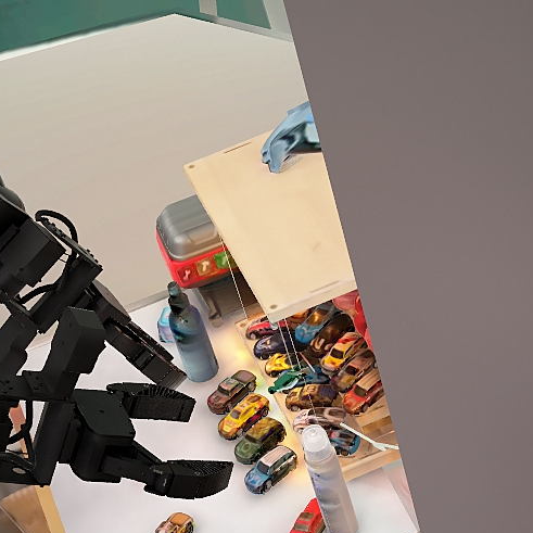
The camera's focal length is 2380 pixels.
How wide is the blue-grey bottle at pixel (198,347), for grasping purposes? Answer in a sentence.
The span of the blue-grey bottle at pixel (198,347) from edge to edge is 0.04 metres.
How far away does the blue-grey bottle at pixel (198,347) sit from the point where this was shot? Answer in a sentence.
In camera coordinates, the blue-grey bottle at pixel (198,347) has a depth of 2.78 metres.
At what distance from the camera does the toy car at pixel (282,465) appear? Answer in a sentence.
The camera sees the toy car at pixel (282,465) at a depth of 2.64 metres.
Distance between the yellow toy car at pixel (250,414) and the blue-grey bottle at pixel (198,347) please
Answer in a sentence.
The blue-grey bottle at pixel (198,347) lies at a distance from the yellow toy car at pixel (250,414) of about 0.11 metres.
